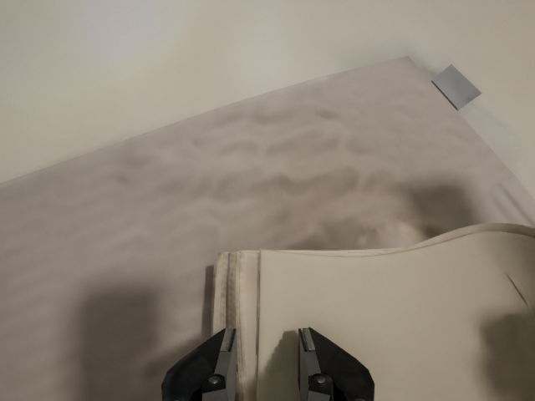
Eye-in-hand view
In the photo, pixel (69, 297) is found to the left of the gripper.
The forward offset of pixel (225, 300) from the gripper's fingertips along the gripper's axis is 3.7 cm.
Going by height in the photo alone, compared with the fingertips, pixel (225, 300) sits higher.
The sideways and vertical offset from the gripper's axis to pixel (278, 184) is 0.9 cm right and 8.2 cm up.
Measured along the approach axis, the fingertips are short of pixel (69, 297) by 8.1 cm.
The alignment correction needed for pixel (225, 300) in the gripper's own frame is 2.5 cm left and 1.5 cm up.
